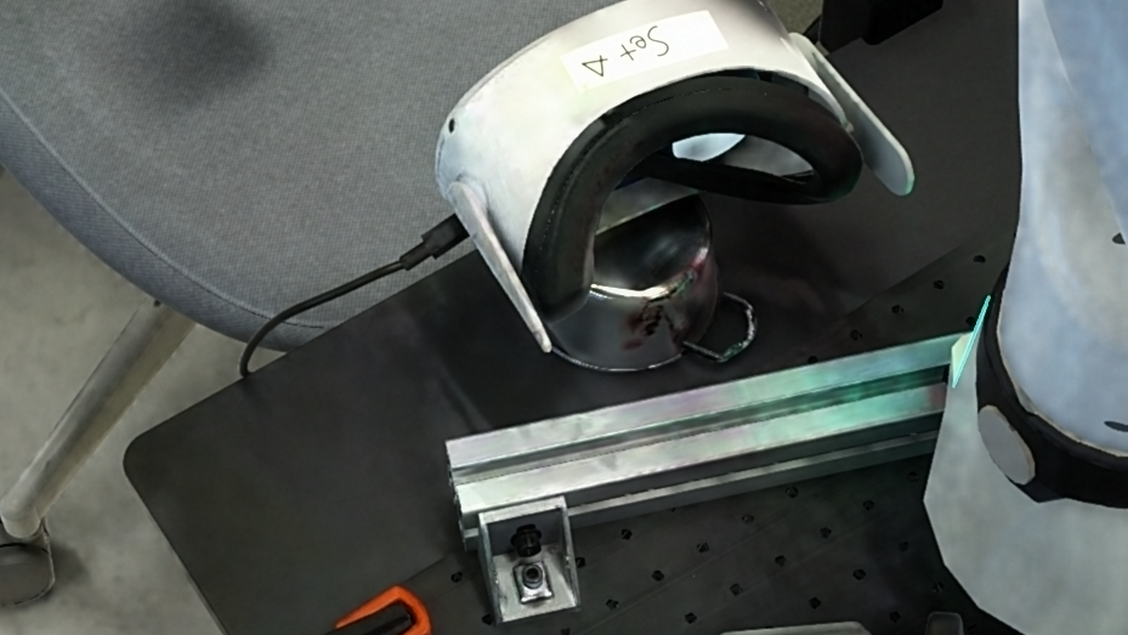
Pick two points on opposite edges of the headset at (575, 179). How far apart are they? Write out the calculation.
Physical size ≈ 22.1 cm
Edges: (399, 257), (831, 66)
Size in pixels = sqrt((831 - 399)^2 + (257 - 66)^2) = 472 px
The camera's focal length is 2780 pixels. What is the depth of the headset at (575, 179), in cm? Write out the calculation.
Depth = focal length * physical size / size in pixels = 2780 * 22.1 / 472 = 130.2 cm
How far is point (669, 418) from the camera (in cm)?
125.7
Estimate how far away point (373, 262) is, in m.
1.651
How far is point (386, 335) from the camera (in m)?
1.345
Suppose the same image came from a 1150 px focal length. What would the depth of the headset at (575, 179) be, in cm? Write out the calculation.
Depth = focal length * physical size / size in pixels = 1150 * 22.1 / 472 = 53.8 cm
